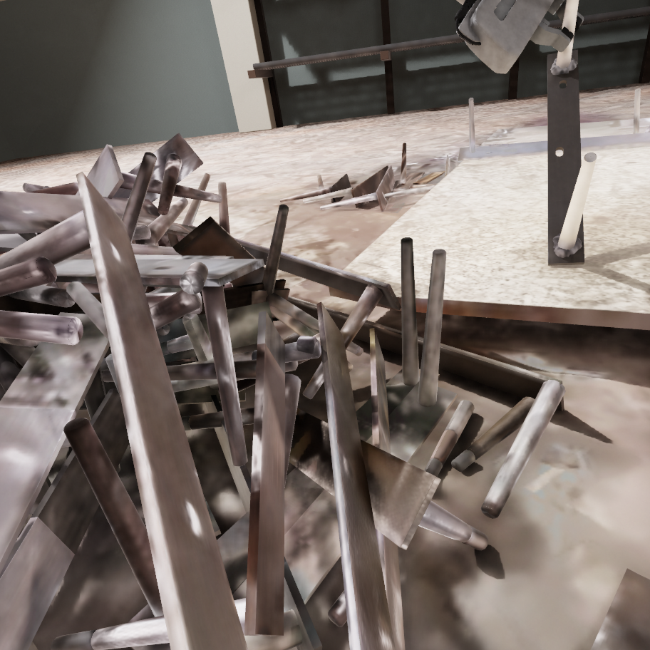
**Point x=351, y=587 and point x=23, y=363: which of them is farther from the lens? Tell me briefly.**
My answer is point x=23, y=363.

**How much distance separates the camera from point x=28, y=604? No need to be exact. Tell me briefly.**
Point x=28, y=604 sits about 10 in away.

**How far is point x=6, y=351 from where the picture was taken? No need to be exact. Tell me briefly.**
It's about 13 in away.

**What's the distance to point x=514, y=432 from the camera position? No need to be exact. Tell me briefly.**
Maybe 15 in.

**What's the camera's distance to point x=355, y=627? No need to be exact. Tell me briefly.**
Estimated at 7 in.

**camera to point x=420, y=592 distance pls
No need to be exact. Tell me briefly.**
I'd say 10 in.

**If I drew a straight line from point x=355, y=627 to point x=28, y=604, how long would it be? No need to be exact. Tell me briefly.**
roughly 7 in

